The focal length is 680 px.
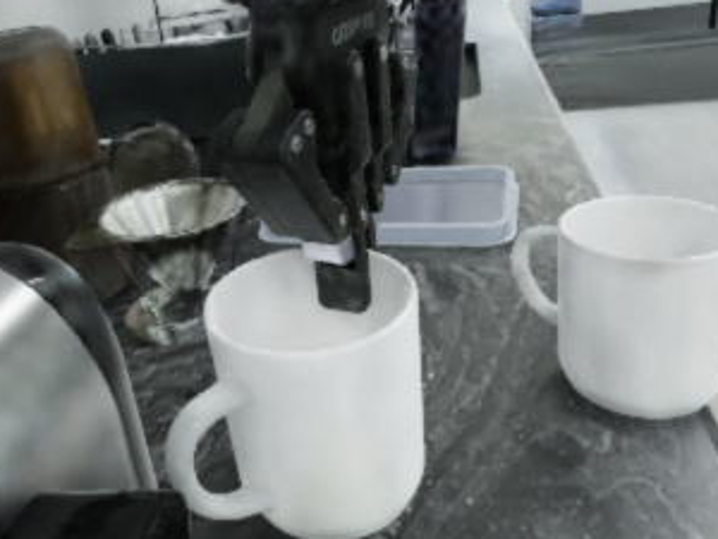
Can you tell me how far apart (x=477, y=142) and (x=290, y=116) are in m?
0.617

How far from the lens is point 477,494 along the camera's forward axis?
32.0 centimetres

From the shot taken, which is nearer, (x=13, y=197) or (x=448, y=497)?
(x=448, y=497)

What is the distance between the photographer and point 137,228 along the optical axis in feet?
1.574

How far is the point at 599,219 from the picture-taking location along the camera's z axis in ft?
1.257

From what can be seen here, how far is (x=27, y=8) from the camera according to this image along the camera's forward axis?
2.454ft

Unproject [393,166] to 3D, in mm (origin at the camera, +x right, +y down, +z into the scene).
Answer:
(14, -43, 284)

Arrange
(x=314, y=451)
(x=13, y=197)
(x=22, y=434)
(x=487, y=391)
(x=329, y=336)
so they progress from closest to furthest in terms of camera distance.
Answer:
(x=22, y=434) < (x=314, y=451) < (x=329, y=336) < (x=487, y=391) < (x=13, y=197)

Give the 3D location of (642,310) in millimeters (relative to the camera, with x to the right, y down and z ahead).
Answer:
(126, 17, 326)

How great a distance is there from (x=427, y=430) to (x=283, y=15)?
0.231 metres

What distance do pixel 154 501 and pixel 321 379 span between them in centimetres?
11.1

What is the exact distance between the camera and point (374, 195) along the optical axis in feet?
0.878

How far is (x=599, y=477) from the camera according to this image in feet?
1.069

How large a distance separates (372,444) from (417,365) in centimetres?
3.3

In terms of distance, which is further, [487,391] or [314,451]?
[487,391]

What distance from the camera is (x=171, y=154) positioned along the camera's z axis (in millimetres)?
645

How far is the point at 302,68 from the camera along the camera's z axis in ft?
0.679
